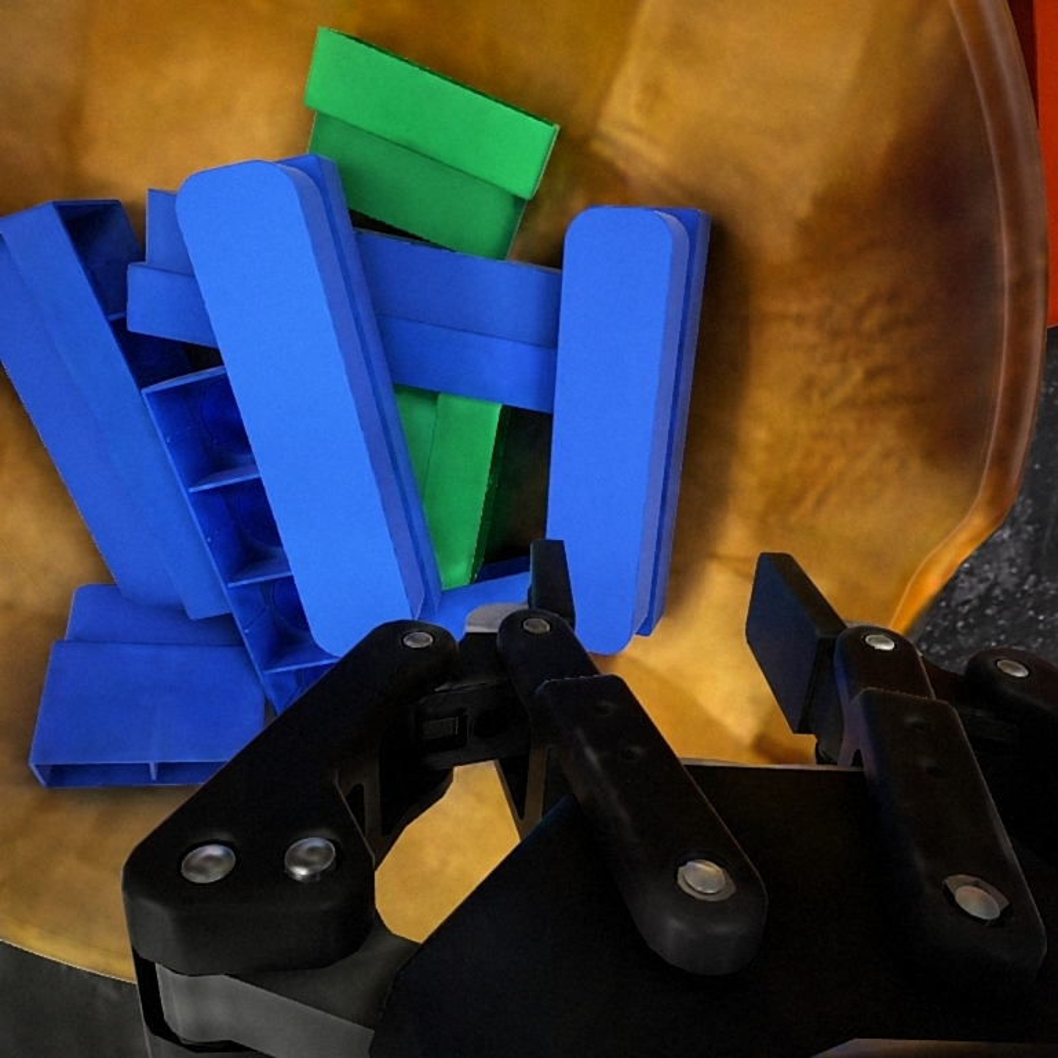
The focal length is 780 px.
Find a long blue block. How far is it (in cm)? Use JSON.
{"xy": [269, 241], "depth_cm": 17.7}
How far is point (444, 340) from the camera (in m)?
0.222
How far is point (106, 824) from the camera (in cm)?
25.6
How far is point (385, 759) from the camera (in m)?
0.124
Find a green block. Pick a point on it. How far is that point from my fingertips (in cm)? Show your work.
Where the fingertips would meet: pixel (655, 580), depth ≈ 17.4 cm
Green block: pixel (391, 124), depth ≈ 20.2 cm
Ahead = object depth − fingertip depth = 20.2 − 17.4 = 2.8 cm
Right of the fingertips ≈ -6.3 cm
Down from the fingertips ≈ -11.5 cm
Straight-line distance = √(ahead² + right² + down²) = √(2.8² + (-6.3)² + (-11.5)²) = 13.4 cm
